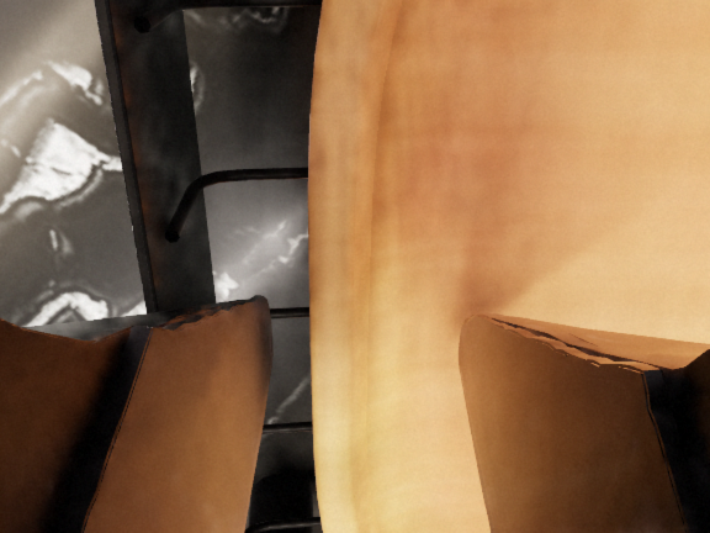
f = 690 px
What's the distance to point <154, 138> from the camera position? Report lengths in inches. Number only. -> 3.6
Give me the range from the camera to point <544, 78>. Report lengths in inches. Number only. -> 4.0
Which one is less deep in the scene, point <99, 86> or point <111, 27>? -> point <111, 27>
